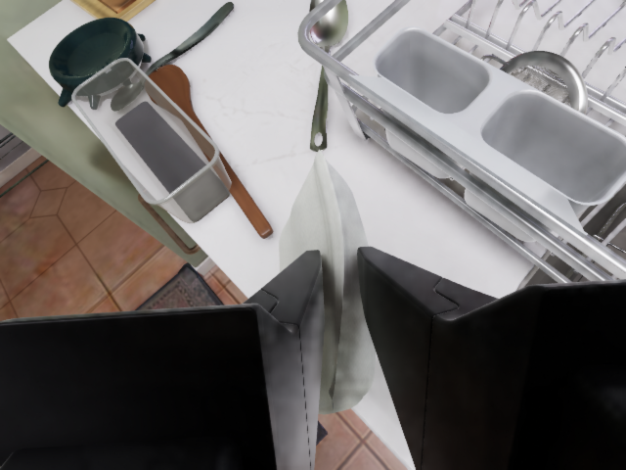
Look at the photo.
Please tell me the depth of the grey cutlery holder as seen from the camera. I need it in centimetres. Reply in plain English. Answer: It's roughly 23.1 centimetres from the lens.
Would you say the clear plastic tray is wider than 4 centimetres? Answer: yep
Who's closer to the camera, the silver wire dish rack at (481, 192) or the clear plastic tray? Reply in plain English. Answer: The silver wire dish rack is nearer.
